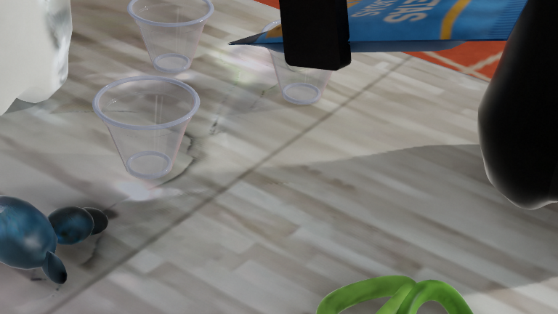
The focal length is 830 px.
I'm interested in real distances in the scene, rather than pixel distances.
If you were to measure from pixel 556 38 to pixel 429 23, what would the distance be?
0.134m

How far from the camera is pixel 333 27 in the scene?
0.259m

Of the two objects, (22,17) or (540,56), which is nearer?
(540,56)

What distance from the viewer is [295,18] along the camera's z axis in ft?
0.876

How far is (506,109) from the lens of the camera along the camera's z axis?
1.289ft

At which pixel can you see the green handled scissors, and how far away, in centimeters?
(366, 291), 35.4 centimeters

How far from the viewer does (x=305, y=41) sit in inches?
10.54

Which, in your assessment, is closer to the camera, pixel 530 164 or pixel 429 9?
pixel 429 9

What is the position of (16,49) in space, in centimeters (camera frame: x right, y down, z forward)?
(-13.6, -5.6, 43.2)

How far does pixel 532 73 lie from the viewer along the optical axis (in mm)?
376

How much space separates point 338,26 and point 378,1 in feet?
0.136

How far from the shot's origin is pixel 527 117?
1.254 feet

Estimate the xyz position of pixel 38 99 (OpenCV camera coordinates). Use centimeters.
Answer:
(-13.7, -3.3, 47.4)

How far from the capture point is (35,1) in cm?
42.9

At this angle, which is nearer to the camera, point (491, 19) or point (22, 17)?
point (491, 19)

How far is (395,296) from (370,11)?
13.2cm

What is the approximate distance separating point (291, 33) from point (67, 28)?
9.07 inches

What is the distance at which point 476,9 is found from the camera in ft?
0.842
